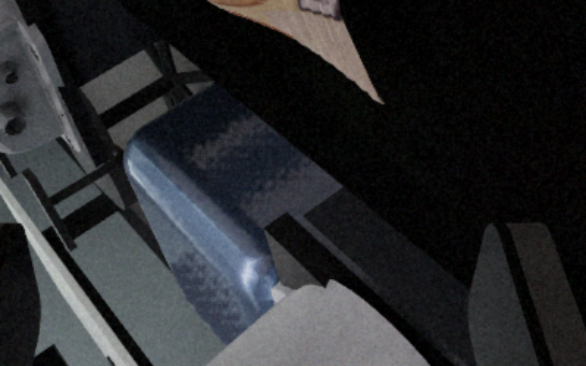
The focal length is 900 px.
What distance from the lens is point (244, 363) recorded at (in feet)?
1.303

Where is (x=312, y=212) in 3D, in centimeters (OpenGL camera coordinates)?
(0.9, -1.3, -41.6)

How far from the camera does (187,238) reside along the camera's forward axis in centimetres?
62.2

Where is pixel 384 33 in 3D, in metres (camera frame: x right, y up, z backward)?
(0.026, 0.042, -0.252)

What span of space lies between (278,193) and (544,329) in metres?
0.494

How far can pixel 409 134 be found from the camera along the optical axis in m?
0.275

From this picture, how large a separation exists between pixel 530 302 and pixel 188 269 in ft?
1.937

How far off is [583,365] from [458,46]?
0.442ft

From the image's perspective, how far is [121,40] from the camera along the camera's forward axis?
743 millimetres

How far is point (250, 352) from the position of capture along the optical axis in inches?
15.91

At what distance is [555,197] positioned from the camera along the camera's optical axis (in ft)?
0.750

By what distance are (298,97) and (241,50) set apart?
0.038 m

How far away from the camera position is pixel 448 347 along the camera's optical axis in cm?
35.7

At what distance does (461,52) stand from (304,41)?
0.044 metres

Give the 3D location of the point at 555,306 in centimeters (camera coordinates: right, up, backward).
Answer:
(3.1, -1.4, -10.8)

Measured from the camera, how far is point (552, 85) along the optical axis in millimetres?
203

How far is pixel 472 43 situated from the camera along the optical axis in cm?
21.9
